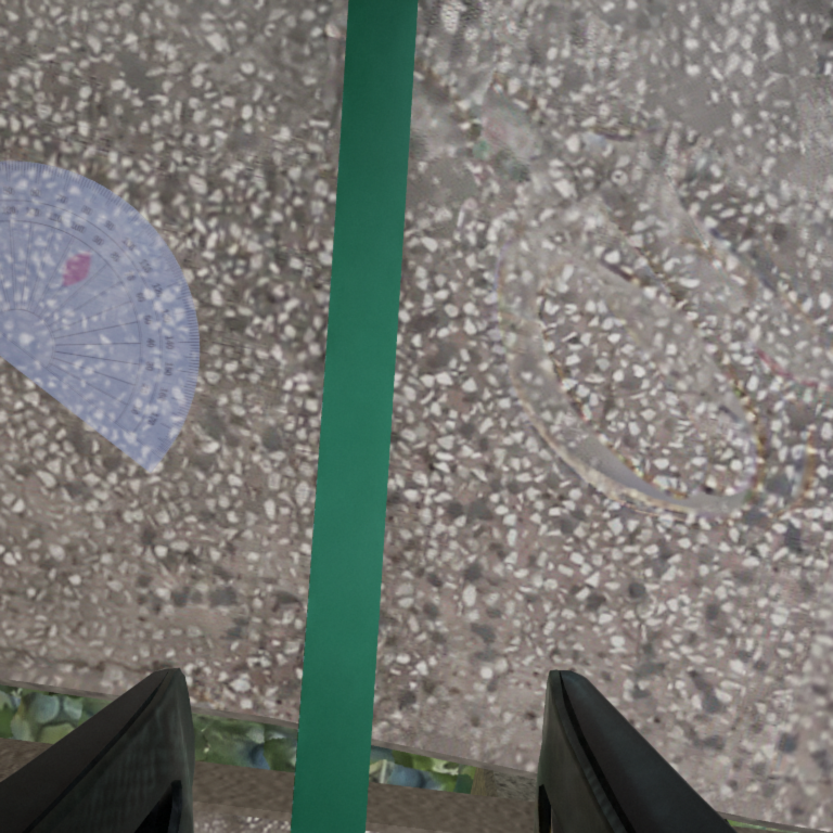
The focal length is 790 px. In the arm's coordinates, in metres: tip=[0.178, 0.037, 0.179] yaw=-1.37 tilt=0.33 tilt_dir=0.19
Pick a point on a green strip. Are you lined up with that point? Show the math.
Green strip: at (362, 205)
Where the gripper would land: (392, 507)
Offset right in the picture ≈ -0.006 m
Offset up in the picture ≈ 0.077 m
Picture right, in the arm's axes = (cos(yaw), sin(yaw)) = (cos(-1.37), sin(-1.37)) = (0.199, -0.980)
Picture up, in the arm's axes = (-sin(yaw), cos(yaw)) = (0.980, 0.199)
Move = offset right × picture right + offset up × picture up = -0.006 × (0.199, -0.980) + 0.077 × (0.980, 0.199) = (0.074, 0.021) m
Goal = tip + move = (0.178, 0.037) + (0.074, 0.021) = (0.252, 0.058) m
Distance to move = √(0.074² + 0.021²) = 0.077 m
Lined up (within 0.02 m)? 0.077 ≥ 0.02, so no
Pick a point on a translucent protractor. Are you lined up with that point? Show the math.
Translucent protractor: at (85, 327)
Where the gripper would land: (392, 507)
Offset right in the picture ≈ -0.085 m
Offset up in the picture ≈ 0.051 m
Picture right, in the arm's axes = (cos(yaw), sin(yaw)) = (cos(-1.37), sin(-1.37)) = (0.199, -0.980)
Picture up, in the arm's axes = (-sin(yaw), cos(yaw)) = (0.980, 0.199)
Move = offset right × picture right + offset up × picture up = -0.085 × (0.199, -0.980) + 0.051 × (0.980, 0.199) = (0.033, 0.093) m
Goal = tip + move = (0.178, 0.037) + (0.033, 0.093) = (0.211, 0.130) m
Distance to move = √(0.033² + 0.093²) = 0.099 m
Lined up (within 0.02 m)? 0.099 ≥ 0.02, so no
